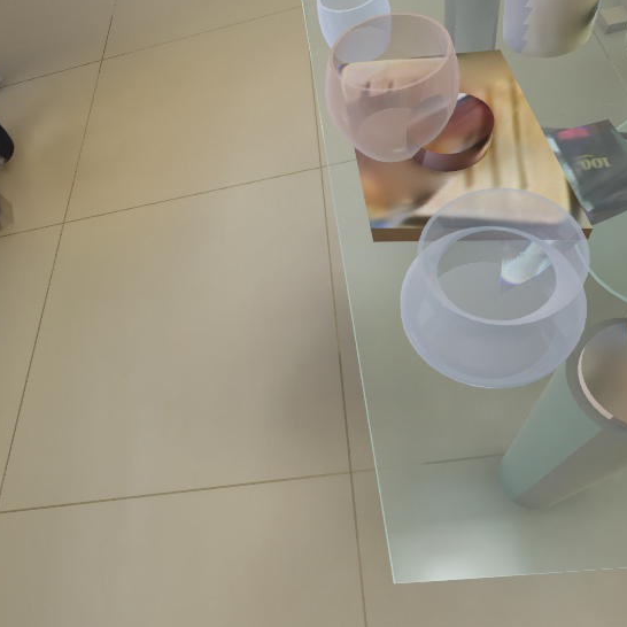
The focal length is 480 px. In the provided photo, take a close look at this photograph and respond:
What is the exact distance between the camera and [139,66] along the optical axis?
49.90 inches

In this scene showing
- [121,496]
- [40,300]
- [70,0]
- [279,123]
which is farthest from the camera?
[70,0]

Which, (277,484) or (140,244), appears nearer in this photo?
(277,484)

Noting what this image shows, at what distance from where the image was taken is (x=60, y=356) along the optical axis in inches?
35.80

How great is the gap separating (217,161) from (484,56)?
74.7 centimetres

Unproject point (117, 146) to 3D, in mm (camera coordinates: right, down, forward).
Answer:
(-467, -401, 1140)

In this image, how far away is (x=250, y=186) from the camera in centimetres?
98.7

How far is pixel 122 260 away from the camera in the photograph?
38.54 inches

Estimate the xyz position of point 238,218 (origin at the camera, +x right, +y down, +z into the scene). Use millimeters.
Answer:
(-150, -191, 957)

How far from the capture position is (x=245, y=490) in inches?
28.61

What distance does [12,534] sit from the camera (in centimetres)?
78.1

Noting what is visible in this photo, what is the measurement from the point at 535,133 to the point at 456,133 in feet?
0.205

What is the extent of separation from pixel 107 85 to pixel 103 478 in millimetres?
1011

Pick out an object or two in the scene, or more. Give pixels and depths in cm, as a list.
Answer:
- clear glass container [494, 308]: 31.1 cm
- translucent pink container [386, 99]: 29.6 cm

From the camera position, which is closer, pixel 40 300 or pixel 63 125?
pixel 40 300

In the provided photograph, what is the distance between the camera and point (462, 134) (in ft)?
1.106

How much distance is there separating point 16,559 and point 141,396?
29.2 centimetres

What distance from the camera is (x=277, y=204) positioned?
0.950 meters
